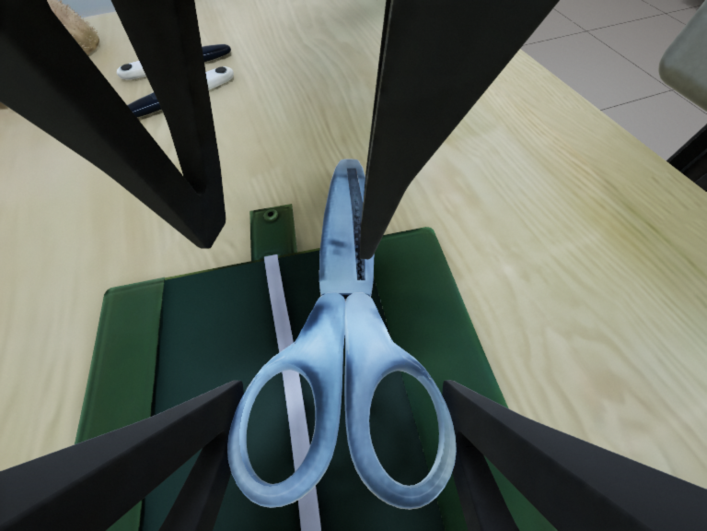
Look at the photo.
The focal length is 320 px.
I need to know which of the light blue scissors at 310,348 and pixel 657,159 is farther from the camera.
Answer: pixel 657,159
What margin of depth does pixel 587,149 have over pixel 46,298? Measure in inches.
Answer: 2.8
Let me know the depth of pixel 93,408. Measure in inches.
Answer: 6.8
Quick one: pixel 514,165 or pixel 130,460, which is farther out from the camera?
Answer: pixel 514,165
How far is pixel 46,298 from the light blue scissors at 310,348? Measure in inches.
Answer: 8.6
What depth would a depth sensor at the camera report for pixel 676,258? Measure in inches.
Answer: 8.9
